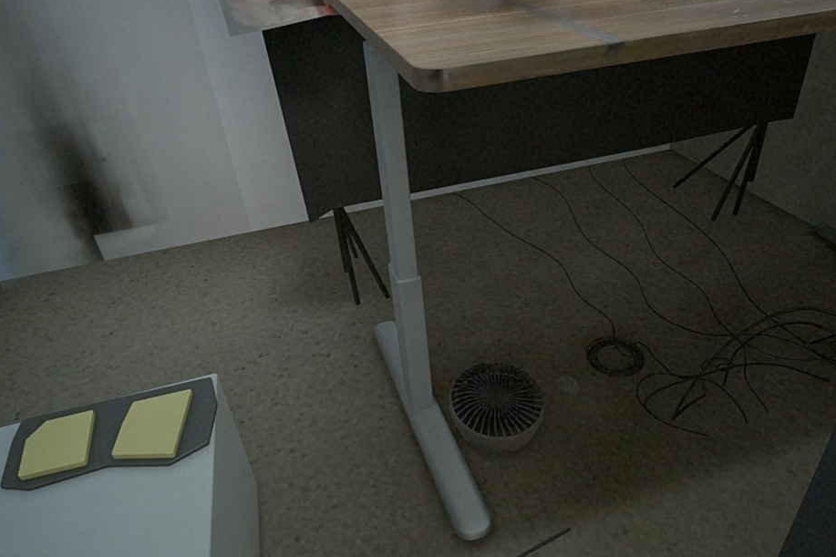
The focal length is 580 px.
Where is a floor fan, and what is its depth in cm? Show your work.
Location: (499, 402)
Endpoints: (462, 372), (530, 439)
Size in the image = sqrt((530 - 462)^2 + (439 - 372)^2) = 95 px
Real size ≈ 20.9 cm
Distance = focal length * real size / size in the image = 580 * 20.9 / 95 = 127.6 cm
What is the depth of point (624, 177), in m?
2.33
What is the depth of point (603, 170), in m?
2.40
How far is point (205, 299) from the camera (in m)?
1.82
